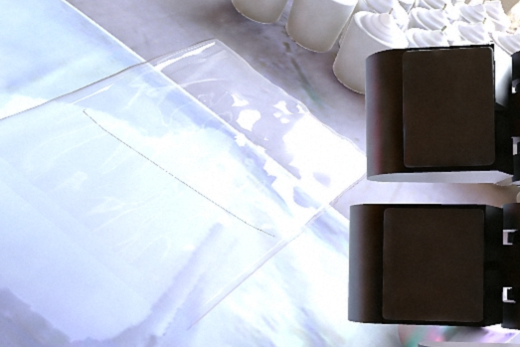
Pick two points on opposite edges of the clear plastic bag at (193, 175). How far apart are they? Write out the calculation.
True size ≈ 11.1 cm
Endpoints: (86, 86), (282, 248)
Size in the image = √((282 - 86)² + (248 - 86)²) = 254 px
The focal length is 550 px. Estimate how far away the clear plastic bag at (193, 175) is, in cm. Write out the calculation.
Depth = focal length · true size / size in the image = 550 · 11.1 / 254 = 24.0 cm
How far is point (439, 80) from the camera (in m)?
0.12
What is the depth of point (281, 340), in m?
0.21
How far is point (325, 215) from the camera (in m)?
0.26
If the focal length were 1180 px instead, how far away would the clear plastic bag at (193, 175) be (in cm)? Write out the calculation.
Depth = focal length · true size / size in the image = 1180 · 11.1 / 254 = 51.6 cm
